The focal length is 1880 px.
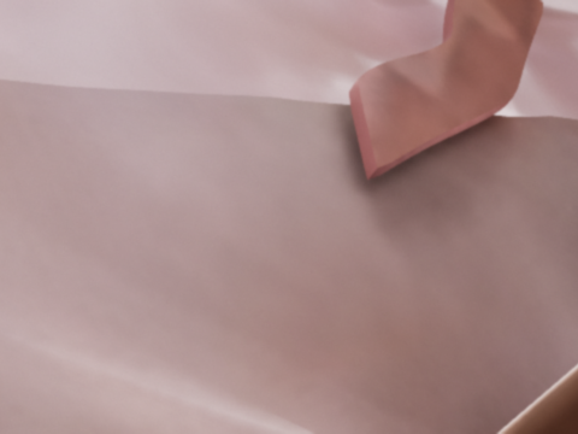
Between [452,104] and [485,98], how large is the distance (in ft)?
0.04

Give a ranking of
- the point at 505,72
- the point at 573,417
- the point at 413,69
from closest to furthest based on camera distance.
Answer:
the point at 573,417, the point at 413,69, the point at 505,72

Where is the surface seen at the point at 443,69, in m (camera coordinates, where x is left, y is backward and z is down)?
(-0.026, -0.318, -0.025)

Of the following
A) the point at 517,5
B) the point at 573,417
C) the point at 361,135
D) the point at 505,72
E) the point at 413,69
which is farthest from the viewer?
the point at 517,5

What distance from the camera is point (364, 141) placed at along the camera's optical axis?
28.3 cm

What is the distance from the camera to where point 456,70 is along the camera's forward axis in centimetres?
32.2

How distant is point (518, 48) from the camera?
0.35m

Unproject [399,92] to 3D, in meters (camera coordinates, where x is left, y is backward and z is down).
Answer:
(-0.017, -0.298, -0.020)

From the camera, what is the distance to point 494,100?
321 mm

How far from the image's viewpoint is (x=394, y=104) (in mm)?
294

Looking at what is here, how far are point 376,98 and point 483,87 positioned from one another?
37mm

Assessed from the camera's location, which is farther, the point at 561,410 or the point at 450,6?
the point at 450,6

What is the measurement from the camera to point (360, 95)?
29.0 centimetres

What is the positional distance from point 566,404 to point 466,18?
17.3 cm

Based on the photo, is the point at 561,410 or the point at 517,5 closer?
the point at 561,410

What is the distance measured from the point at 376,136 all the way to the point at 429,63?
0.124ft

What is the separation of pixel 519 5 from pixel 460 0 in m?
0.02

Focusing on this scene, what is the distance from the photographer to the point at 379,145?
0.924ft

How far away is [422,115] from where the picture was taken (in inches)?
11.69

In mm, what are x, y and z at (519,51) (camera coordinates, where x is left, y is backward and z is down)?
(-42, -346, -30)

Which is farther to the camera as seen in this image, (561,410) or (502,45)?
(502,45)

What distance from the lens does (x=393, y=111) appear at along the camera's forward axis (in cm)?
29.2
